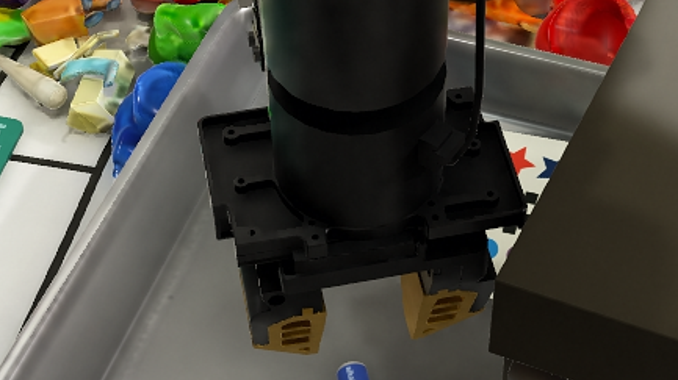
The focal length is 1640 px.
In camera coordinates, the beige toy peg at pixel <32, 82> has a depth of 790 mm.
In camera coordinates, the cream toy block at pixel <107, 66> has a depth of 786 mm.
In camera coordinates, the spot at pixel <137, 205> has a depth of 709 mm.
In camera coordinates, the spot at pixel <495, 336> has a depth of 523 mm.
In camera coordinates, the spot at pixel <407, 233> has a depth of 540 mm.
